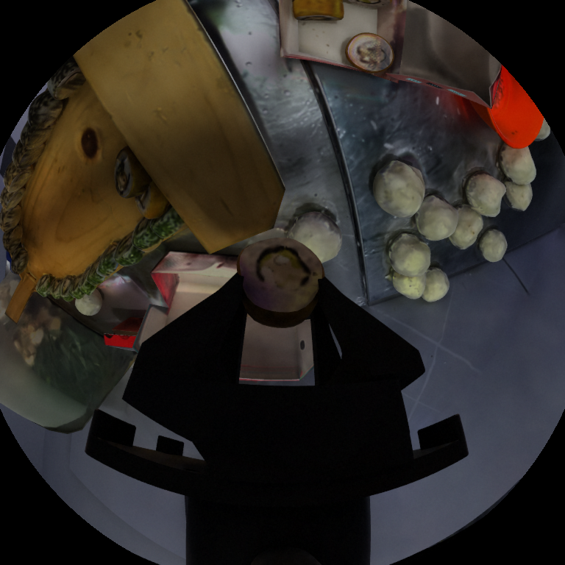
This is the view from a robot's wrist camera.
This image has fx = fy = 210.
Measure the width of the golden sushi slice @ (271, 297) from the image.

0.040 m.

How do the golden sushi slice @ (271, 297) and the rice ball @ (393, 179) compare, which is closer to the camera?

The golden sushi slice.

